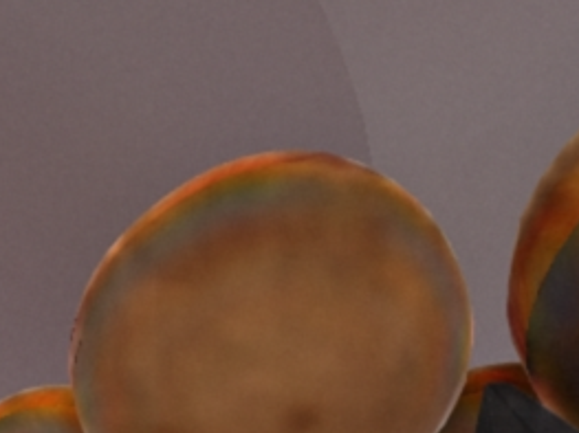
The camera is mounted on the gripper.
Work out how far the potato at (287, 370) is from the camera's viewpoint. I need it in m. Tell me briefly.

About 0.113 m from the camera.

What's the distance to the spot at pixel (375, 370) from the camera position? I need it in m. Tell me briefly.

I'd say 0.117 m.

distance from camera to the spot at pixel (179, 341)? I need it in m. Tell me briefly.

About 0.114 m from the camera.

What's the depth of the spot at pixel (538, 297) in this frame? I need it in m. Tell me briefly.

0.123 m, roughly.

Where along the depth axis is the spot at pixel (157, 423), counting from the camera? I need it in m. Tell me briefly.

0.117 m from the camera.

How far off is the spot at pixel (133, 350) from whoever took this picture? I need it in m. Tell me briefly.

It's about 0.117 m away.

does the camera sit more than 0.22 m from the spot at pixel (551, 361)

no

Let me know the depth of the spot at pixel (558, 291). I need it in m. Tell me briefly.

Looks like 0.120 m.

